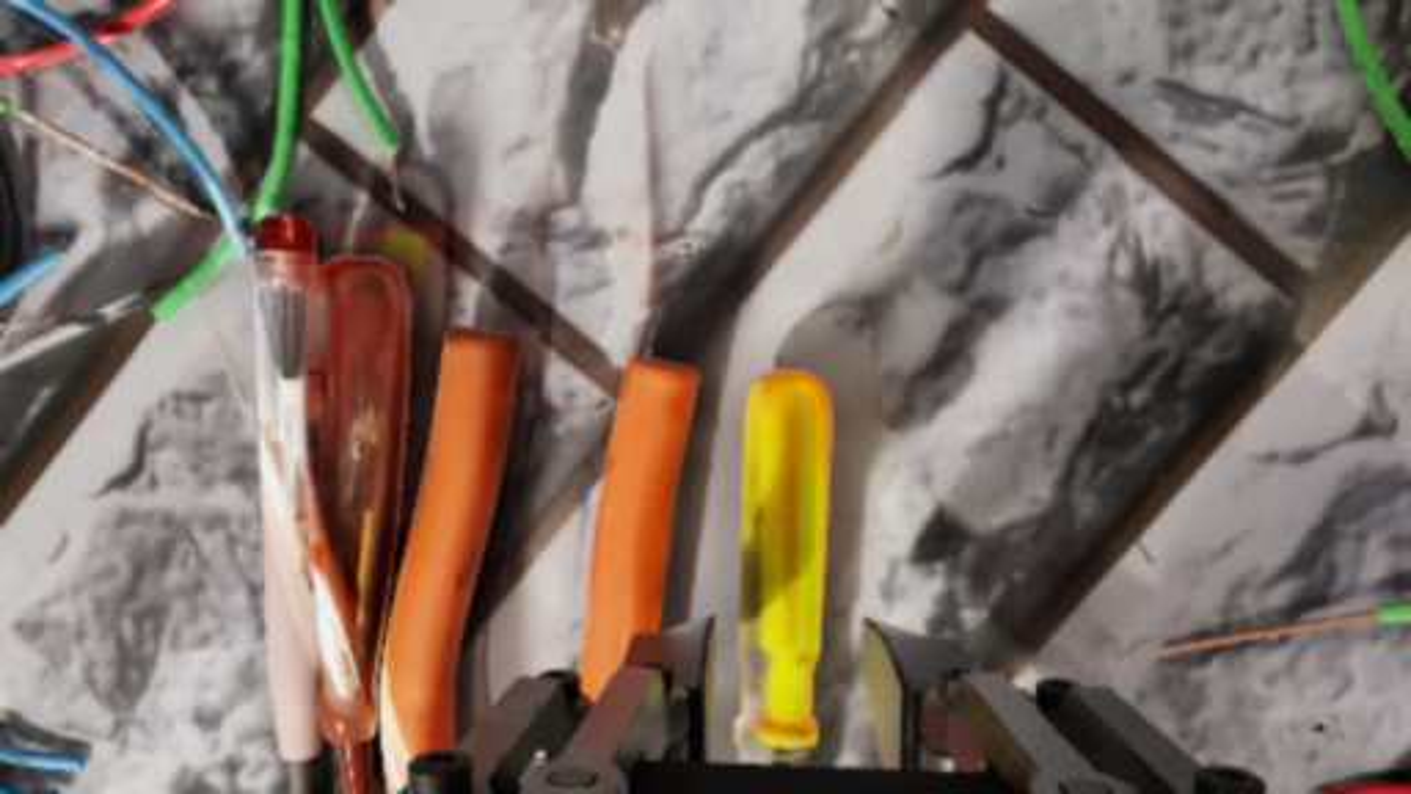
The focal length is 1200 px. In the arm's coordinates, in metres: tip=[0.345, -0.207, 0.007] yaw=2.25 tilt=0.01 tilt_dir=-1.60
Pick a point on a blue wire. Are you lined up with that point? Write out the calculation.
Blue wire: at (108, 64)
Spot straight below the gripper: (786, 614)
Offset right in the image ≈ -0.132 m
Offset up in the image ≈ 0.109 m
Image right, in the arm's axes = (cos(yaw), sin(yaw)) = (cos(2.25), sin(2.25)) = (-0.628, 0.778)
Image up, in the arm's axes = (-sin(yaw), cos(yaw)) = (-0.778, -0.628)
Move = offset right × image right + offset up × image up = -0.132 × (-0.628, 0.778) + 0.109 × (-0.778, -0.628) = (-0.002, -0.171) m
Target = tip + move = (0.345, -0.207) + (-0.002, -0.171) = (0.343, -0.378) m
Length of the move = √((-0.002)² + (-0.171)²) = 0.171 m
Lined up (within 0.02 m)? 0.171 ≥ 0.02, so no
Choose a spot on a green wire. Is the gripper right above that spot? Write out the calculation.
Green wire: at (337, 37)
Spot straight below the gripper: (786, 614)
Offset right in the image ≈ -0.088 m
Offset up in the image ≈ 0.115 m
Image right, in the arm's axes = (cos(yaw), sin(yaw)) = (cos(2.25), sin(2.25)) = (-0.628, 0.778)
Image up, in the arm's axes = (-sin(yaw), cos(yaw)) = (-0.778, -0.628)
Move = offset right × image right + offset up × image up = -0.088 × (-0.628, 0.778) + 0.115 × (-0.778, -0.628) = (-0.034, -0.141) m
Target = tip + move = (0.345, -0.207) + (-0.034, -0.141) = (0.311, -0.348) m
Length of the move = √((-0.034)² + (-0.141)²) = 0.145 m
Lined up (within 0.02 m)? 0.145 ≥ 0.02, so no
